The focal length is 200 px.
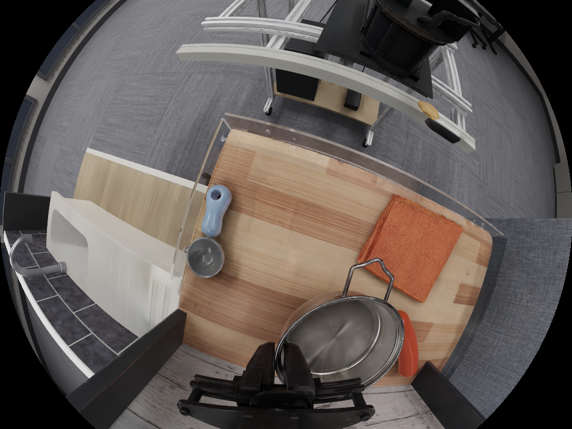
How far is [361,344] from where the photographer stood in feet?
0.463

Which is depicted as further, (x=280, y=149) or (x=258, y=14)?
(x=258, y=14)

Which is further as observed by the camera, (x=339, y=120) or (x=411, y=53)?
(x=339, y=120)

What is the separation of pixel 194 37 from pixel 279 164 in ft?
4.621

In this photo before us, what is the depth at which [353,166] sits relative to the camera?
18.4 centimetres

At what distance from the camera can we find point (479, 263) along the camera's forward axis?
0.591 feet

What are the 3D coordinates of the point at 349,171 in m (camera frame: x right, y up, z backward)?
(0.062, 0.042, -0.184)

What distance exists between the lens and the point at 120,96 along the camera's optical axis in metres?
0.808

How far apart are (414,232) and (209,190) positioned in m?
0.206

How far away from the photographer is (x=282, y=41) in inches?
8.18

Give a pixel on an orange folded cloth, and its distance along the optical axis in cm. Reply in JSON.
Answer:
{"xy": [409, 246], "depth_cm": 17.2}

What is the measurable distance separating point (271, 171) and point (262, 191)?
0.021m

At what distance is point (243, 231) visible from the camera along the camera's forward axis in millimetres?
182

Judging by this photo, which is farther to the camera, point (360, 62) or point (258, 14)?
point (258, 14)

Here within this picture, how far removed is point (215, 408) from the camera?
0.057 m

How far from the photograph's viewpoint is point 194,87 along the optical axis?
804 millimetres

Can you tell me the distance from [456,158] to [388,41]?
108.2 cm

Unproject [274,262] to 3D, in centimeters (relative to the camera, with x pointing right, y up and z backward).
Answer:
(-1.1, -4.5, -18.1)
